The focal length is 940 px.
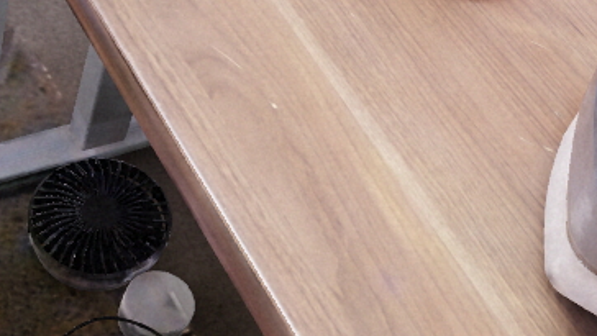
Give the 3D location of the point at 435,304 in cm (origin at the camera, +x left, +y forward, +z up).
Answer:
(-6.9, 46.9, -6.9)

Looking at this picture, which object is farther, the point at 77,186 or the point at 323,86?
the point at 77,186

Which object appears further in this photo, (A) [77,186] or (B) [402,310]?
(A) [77,186]

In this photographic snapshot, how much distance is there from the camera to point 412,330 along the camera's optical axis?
454 millimetres

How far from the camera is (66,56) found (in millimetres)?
1658

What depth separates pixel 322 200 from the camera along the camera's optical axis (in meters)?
0.485

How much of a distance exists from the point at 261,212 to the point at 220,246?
0.087 feet

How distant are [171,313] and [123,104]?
0.340m

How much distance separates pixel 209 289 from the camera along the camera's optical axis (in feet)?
4.802

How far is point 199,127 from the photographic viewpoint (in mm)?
488

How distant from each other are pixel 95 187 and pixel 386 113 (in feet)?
3.184

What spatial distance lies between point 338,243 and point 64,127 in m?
1.130

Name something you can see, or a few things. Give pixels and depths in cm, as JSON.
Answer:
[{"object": "floor fan", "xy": [91, 205], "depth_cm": 138.0}]

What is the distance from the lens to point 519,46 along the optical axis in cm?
62.8

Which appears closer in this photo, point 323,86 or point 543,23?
point 323,86

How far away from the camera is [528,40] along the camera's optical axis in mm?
636

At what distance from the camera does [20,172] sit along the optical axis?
1.442 metres

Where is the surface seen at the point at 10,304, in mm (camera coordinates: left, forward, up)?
(409, 1339, -194)
